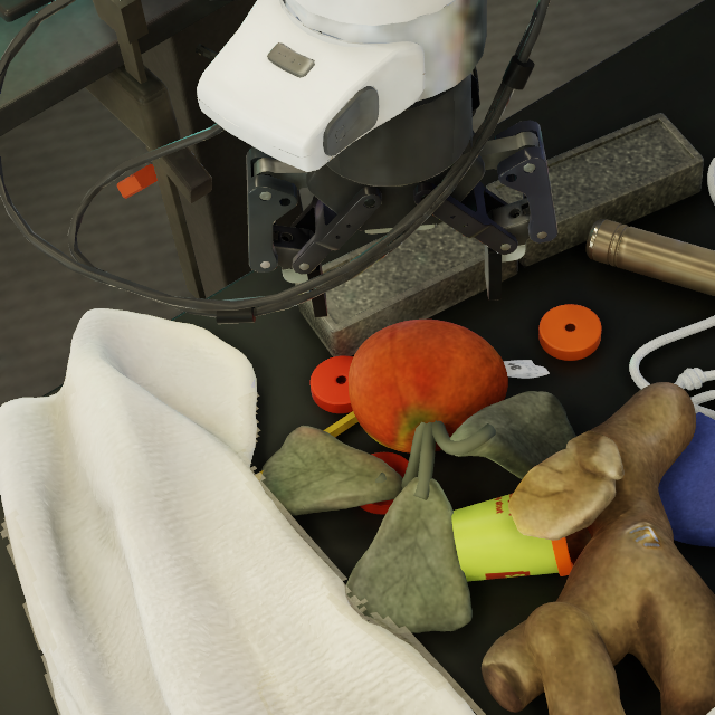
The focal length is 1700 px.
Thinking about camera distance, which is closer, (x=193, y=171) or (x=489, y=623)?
(x=489, y=623)

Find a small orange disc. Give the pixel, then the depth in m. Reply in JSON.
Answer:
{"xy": [580, 339], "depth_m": 0.966}

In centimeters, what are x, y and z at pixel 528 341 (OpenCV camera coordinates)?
(9.9, -0.9, 98.2)

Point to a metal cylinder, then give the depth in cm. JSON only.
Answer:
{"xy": [684, 263], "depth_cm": 97.9}

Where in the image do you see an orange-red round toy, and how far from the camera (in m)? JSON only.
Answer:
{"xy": [420, 382], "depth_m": 0.887}

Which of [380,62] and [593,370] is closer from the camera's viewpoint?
[380,62]

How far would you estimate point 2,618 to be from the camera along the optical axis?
2.943 feet

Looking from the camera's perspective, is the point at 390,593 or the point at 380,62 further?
the point at 390,593

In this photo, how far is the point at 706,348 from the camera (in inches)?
38.06

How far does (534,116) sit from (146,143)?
0.820ft

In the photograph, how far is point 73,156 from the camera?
217.4 centimetres

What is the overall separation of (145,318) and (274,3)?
0.315 meters

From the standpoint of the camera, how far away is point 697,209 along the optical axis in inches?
40.70

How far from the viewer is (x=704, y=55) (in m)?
1.119

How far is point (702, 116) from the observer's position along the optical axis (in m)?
1.083

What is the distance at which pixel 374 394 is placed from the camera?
0.896 meters

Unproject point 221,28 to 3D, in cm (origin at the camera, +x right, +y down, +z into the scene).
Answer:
(-9.8, -23.7, 122.3)

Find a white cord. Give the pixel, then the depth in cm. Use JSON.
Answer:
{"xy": [644, 350], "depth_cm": 95.6}

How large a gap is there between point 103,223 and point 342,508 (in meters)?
1.260

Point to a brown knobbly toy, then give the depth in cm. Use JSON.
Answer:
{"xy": [615, 505], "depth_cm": 85.4}

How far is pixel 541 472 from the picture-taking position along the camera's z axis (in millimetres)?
851

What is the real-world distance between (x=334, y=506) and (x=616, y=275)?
23.7 centimetres
